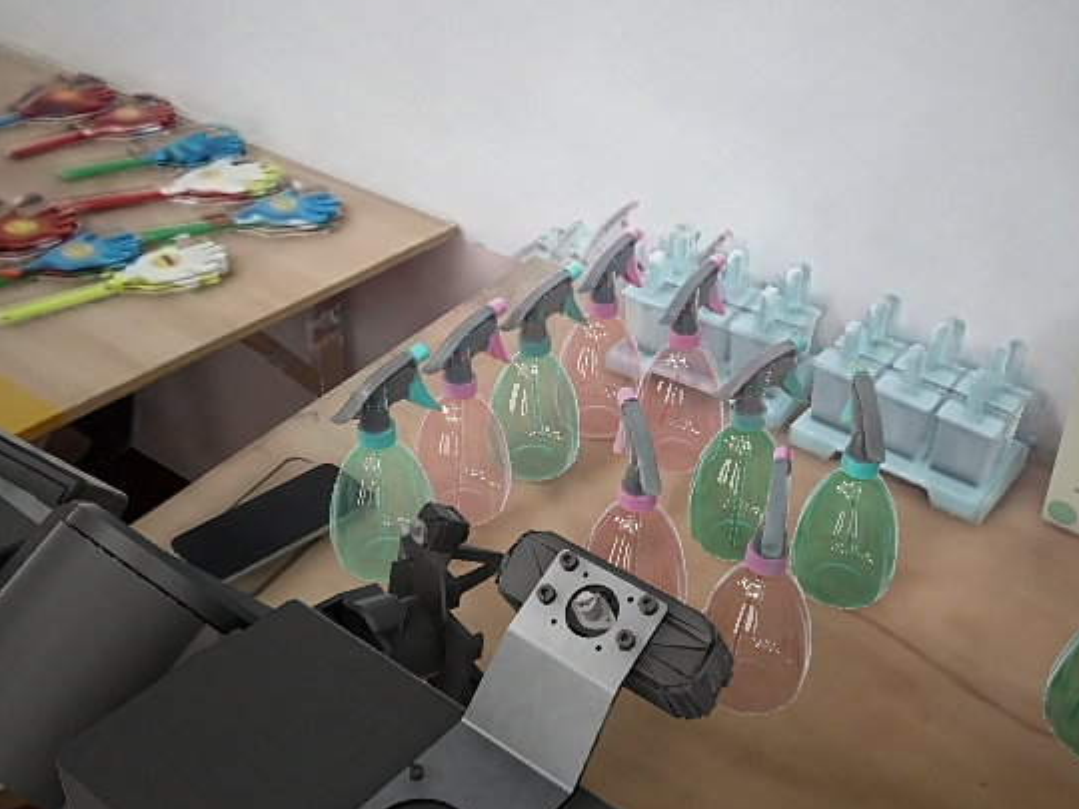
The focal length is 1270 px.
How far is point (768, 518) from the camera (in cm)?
88.8
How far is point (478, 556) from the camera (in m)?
0.96
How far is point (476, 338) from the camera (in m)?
1.07
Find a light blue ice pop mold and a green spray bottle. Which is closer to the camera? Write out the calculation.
Light blue ice pop mold: pixel (962, 434), depth ~ 115.4 cm
Green spray bottle: pixel (852, 548), depth ~ 102.0 cm
Compare the depths: 102.0 < 115.4
Closer to the camera: green spray bottle
